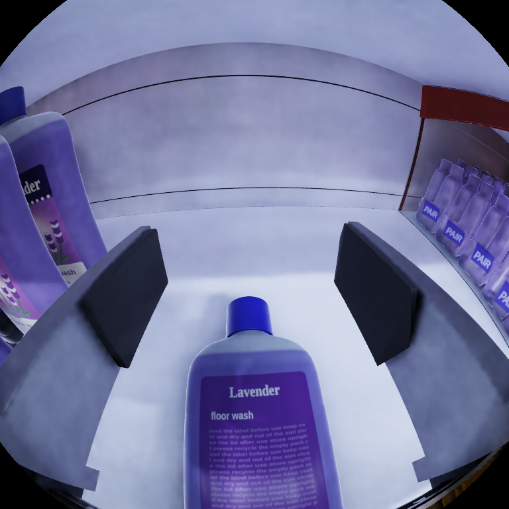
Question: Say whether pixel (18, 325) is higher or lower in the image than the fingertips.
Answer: lower

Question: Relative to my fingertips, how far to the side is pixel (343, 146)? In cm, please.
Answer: 17.2 centimeters to the right

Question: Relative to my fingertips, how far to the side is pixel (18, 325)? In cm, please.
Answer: 24.0 centimeters to the left

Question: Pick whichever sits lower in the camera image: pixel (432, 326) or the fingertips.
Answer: pixel (432, 326)

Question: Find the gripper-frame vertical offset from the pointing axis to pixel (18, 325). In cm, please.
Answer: 8.4 centimeters down

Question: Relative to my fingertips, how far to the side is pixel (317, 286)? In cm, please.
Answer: 8.0 centimeters to the right

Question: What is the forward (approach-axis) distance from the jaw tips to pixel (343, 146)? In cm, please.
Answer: 31.9 centimeters

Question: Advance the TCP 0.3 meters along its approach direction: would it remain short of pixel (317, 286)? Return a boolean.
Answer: false

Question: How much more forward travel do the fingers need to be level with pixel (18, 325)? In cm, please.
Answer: 1.2 centimeters

